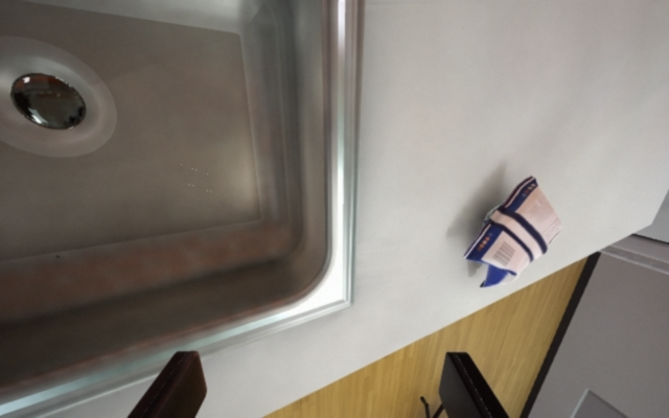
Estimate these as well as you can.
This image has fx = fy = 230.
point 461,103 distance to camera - 25 centimeters.
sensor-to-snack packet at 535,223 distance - 28 centimeters.
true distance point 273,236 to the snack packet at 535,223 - 33 centimeters.
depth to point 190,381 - 7 centimeters.
